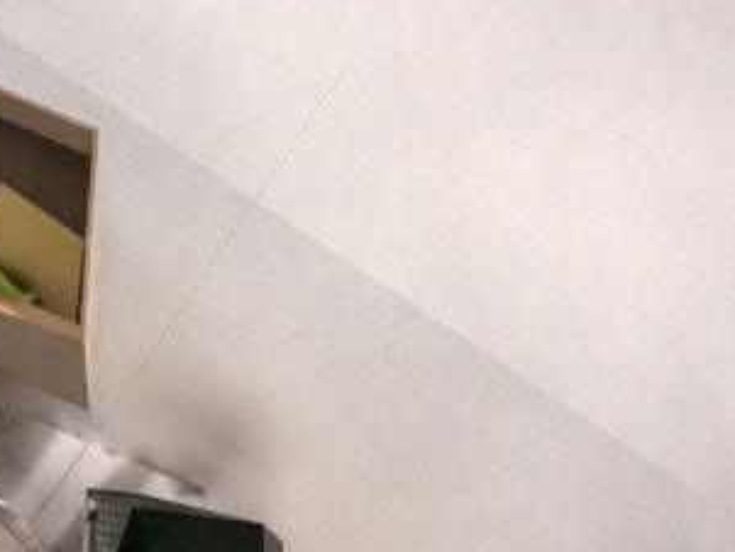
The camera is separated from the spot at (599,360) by 4.73 metres.
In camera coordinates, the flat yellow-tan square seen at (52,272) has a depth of 4.41 metres.
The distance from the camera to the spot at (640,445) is 4.70 metres.
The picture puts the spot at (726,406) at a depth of 4.73 metres.
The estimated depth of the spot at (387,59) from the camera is 4.84 metres.
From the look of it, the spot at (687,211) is 4.80 metres from the camera.
